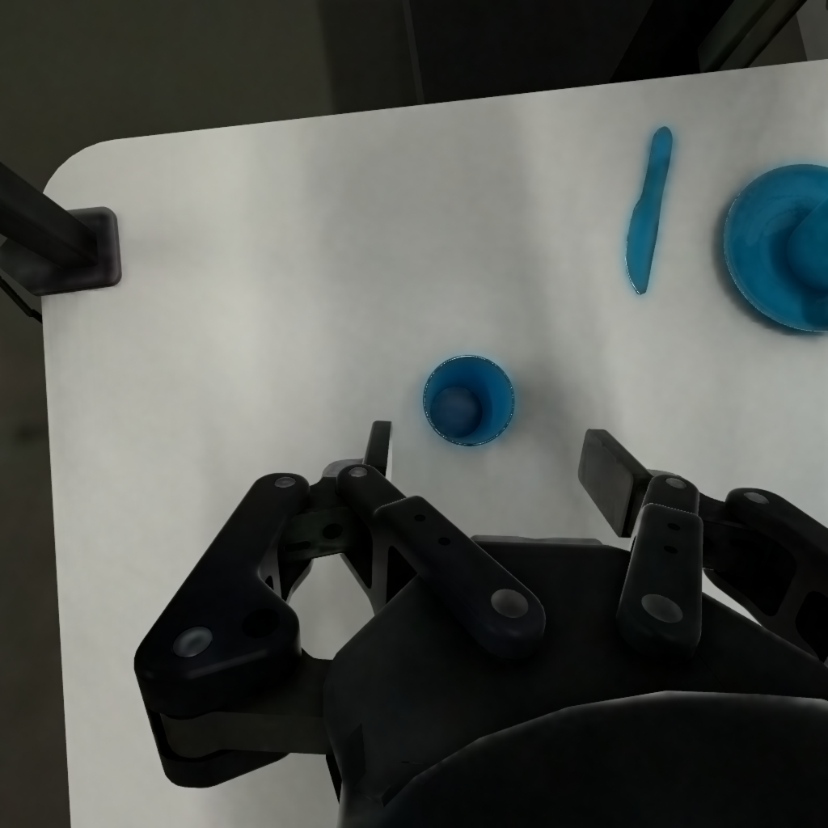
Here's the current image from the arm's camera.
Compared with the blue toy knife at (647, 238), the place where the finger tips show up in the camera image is lower.
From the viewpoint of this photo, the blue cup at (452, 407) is 0.24 m away.
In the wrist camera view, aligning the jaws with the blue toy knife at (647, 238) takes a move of 0.11 m to the right and 0.07 m up.
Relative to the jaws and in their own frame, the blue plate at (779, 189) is 0.19 m to the right, 0.10 m up and 0.13 m forward.
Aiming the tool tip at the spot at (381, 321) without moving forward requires 0.05 m to the left and 0.03 m up.
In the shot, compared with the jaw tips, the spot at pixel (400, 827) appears lower.
